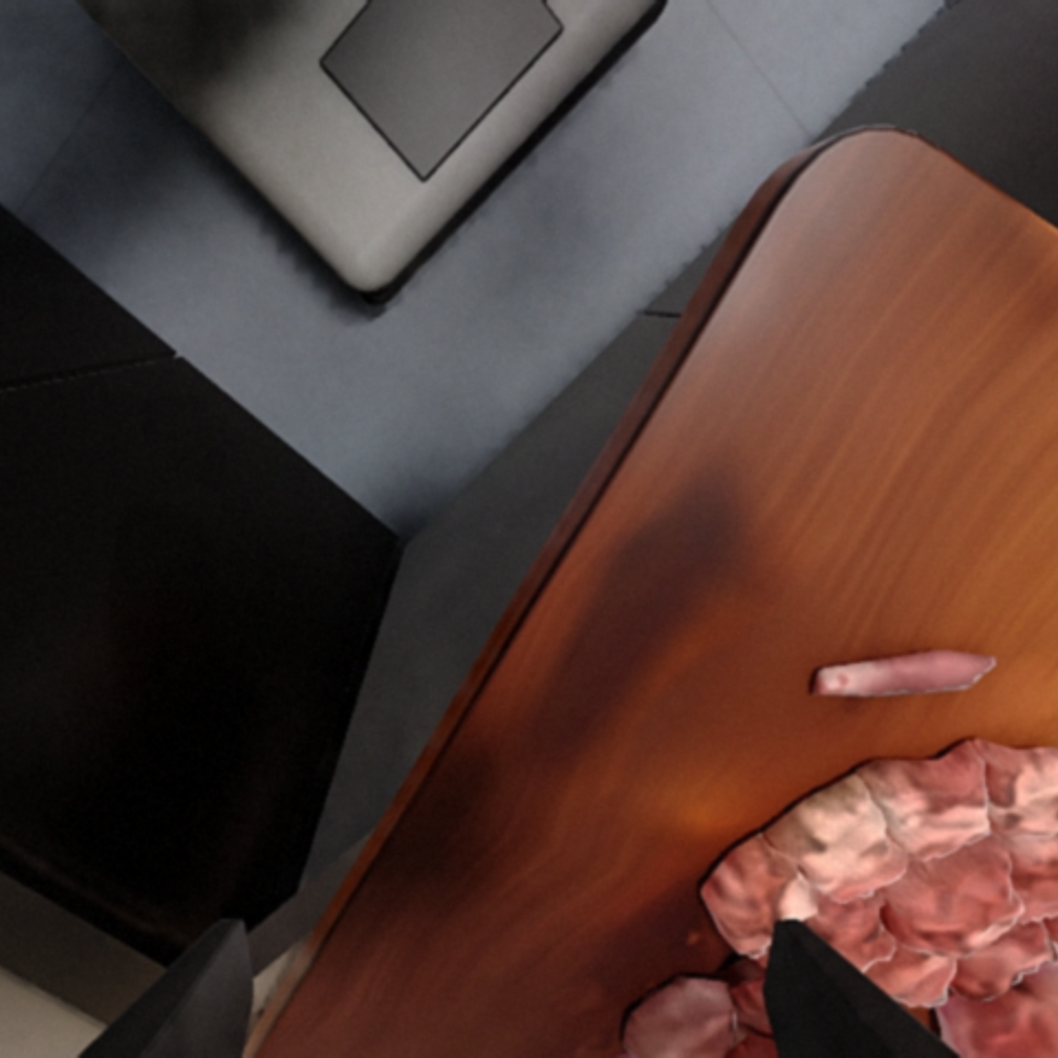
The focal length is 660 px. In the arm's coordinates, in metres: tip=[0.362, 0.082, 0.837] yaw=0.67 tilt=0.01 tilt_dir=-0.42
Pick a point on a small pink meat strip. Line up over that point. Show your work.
Small pink meat strip: pixel (924, 673)
Going straight down, the gripper lands at: (485, 358)
Error right in the image ≈ 0.119 m
Error up in the image ≈ -0.017 m
Image right, in the arm's axes = (cos(yaw), sin(yaw)) = (cos(0.67), sin(0.67)) = (0.784, 0.621)
Image up, in the arm's axes = (-sin(yaw), cos(yaw)) = (-0.621, 0.784)
Move = error right × image right + error up × image up = 0.119 × (0.784, 0.621) + (-0.017) × (-0.621, 0.784) = (0.104, 0.061) m
Target = tip + move = (0.362, 0.082) + (0.104, 0.061) = (0.466, 0.143) m
Length of the move = √(0.104² + 0.061²) = 0.121 m
Already lined up (within 0.02 m)? 0.121 ≥ 0.02, so no
